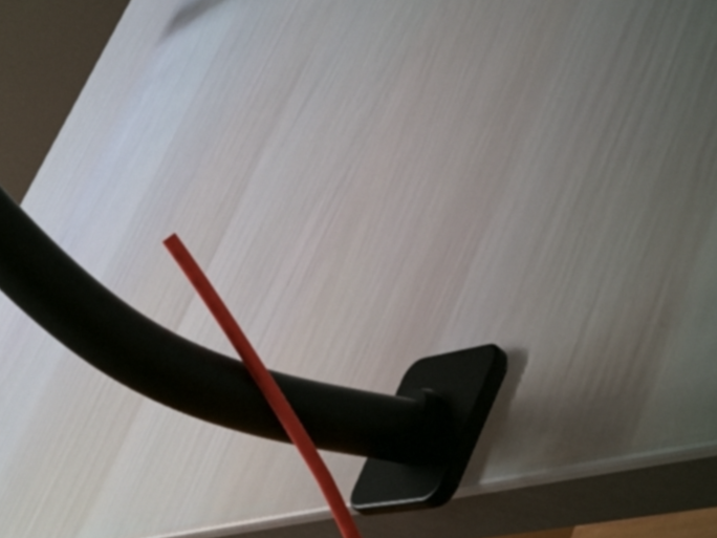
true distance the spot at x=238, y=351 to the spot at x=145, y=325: 0.03 m.
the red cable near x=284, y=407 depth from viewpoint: 0.54 m.
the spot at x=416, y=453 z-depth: 0.57 m.
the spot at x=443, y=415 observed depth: 0.57 m.
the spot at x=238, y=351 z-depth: 0.54 m.
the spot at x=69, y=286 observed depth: 0.51 m.
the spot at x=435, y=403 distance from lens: 0.57 m.
